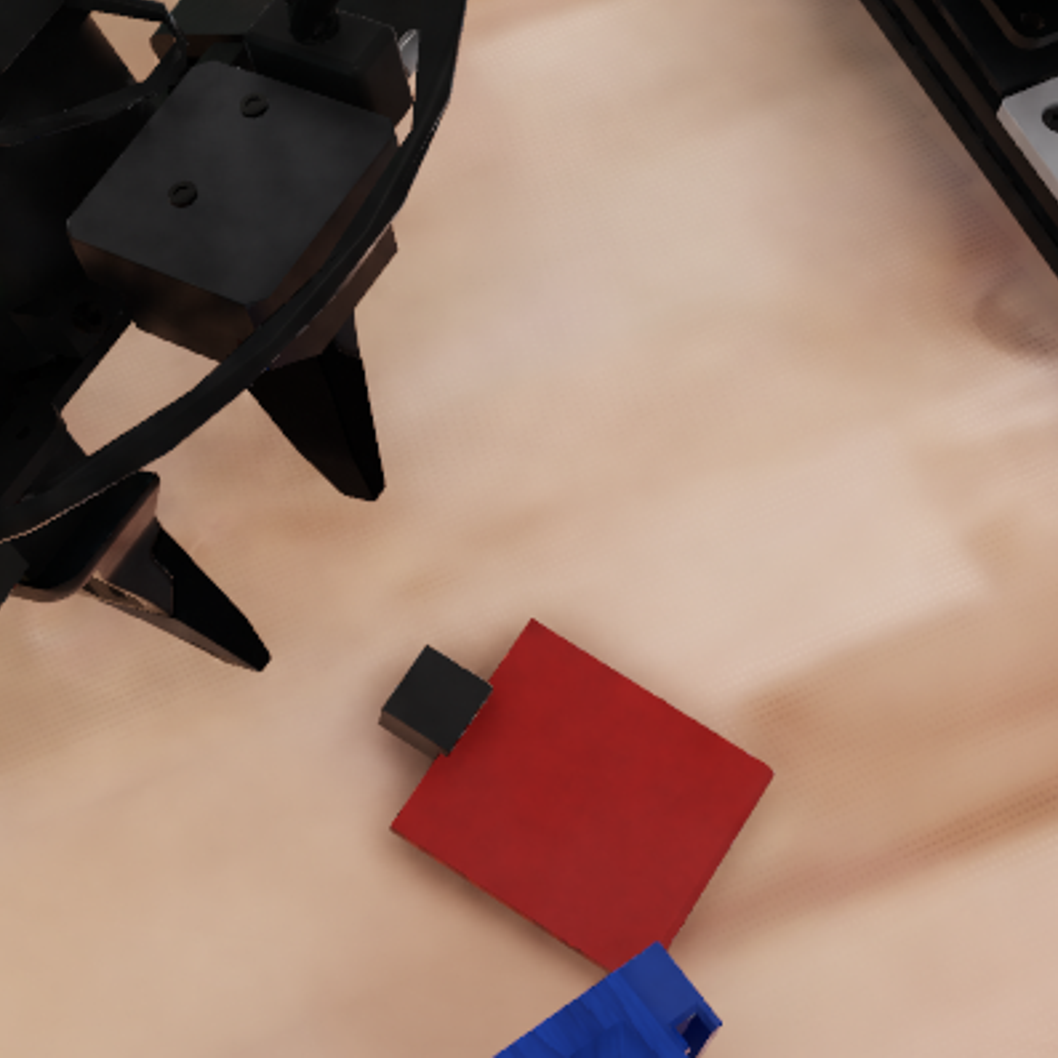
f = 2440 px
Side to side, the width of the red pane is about 7.6 cm.
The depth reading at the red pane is 51.1 cm.
